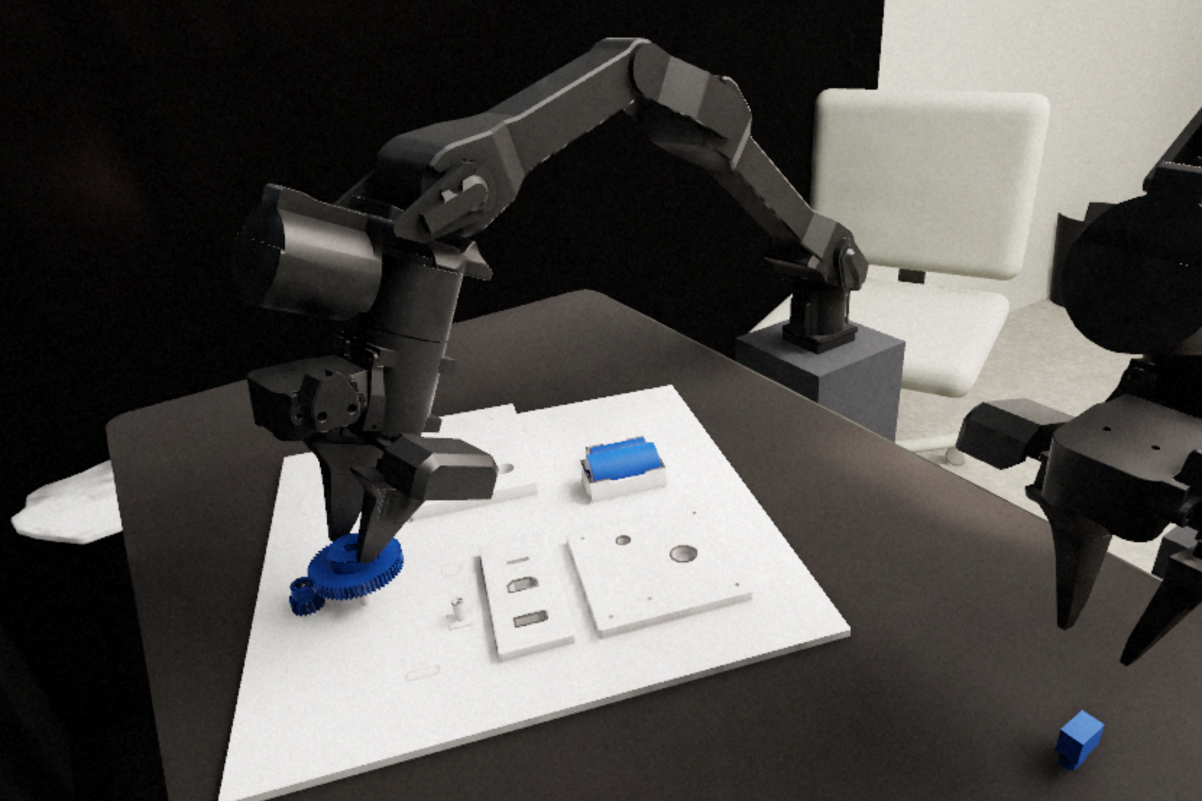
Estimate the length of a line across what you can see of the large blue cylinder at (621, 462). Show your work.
Actual size ≈ 6.3 cm
Edges: (585, 470), (659, 455)
Size in pixels = √((659 - 585)² + (470 - 455)²) = 76 px
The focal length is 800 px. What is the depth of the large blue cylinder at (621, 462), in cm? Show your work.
Distance from the camera = focal length · actual size / size in pixels = 800 · 6.3 / 76 = 66.3 cm
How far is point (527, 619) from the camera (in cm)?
54.3
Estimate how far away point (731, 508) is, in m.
0.65
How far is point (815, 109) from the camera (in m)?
1.98
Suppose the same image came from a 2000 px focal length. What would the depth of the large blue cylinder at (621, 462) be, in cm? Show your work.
Distance from the camera = focal length · actual size / size in pixels = 2000 · 6.3 / 76 = 165.8 cm
